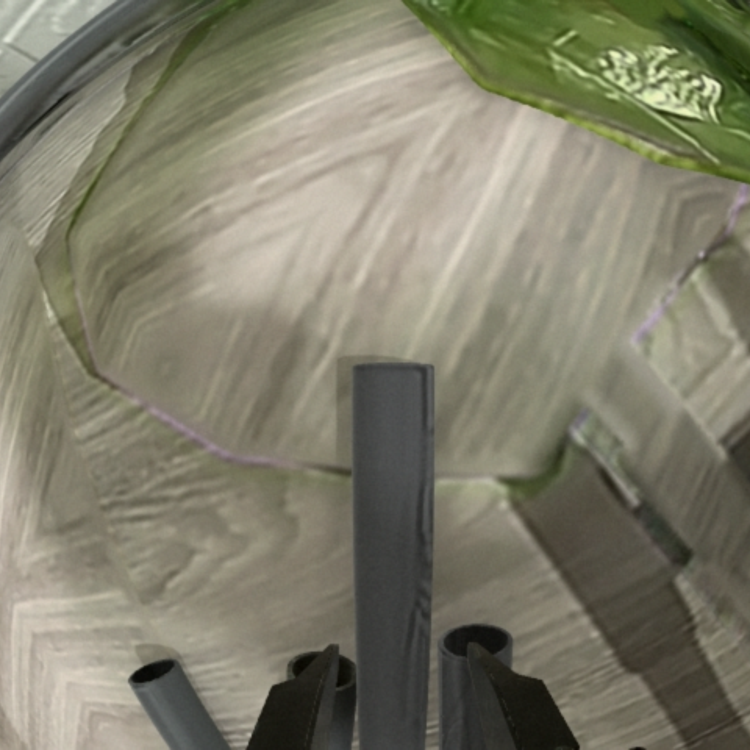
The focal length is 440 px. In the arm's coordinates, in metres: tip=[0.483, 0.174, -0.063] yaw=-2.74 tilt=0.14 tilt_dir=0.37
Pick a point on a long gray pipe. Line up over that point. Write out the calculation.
Long gray pipe: pixel (405, 567)
Where the gripper would land: (406, 637)
Offset right in the image ~ -0.001 m
Offset up in the image ~ 0.025 m
Image right, in the arm's axes = (cos(yaw), sin(yaw)) = (cos(-2.74), sin(-2.74)) = (-0.920, -0.391)
Image up, in the arm's axes = (-sin(yaw), cos(yaw)) = (0.391, -0.920)
Move = offset right * image right + offset up * image up = -0.001 * (-0.920, -0.391) + 0.025 * (0.391, -0.920) = (0.011, -0.023) m
New position = tip + move = (0.483, 0.174) + (0.011, -0.023) = (0.494, 0.151) m
Distance to move = sqrt(0.011**2 + (-0.023)**2) = 0.025 m
Lined up already (within 0.02 m)? 0.025 >= 0.02, so no
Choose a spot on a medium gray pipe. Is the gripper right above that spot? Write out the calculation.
Medium gray pipe: pixel (150, 686)
Where the gripper would land: (406, 637)
Offset right in the image ~ -0.110 m
Offset up in the image ~ -0.050 m
Image right, in the arm's axes = (cos(yaw), sin(yaw)) = (cos(-2.74), sin(-2.74)) = (-0.920, -0.391)
Image up, in the arm's axes = (-sin(yaw), cos(yaw)) = (0.391, -0.920)
Move = offset right * image right + offset up * image up = -0.110 * (-0.920, -0.391) + (-0.050) * (0.391, -0.920) = (0.082, 0.089) m
New position = tip + move = (0.483, 0.174) + (0.082, 0.089) = (0.565, 0.263) m
Distance to move = sqrt(0.082**2 + 0.089**2) = 0.121 m
Lined up (within 0.02 m)? 0.121 >= 0.02, so no
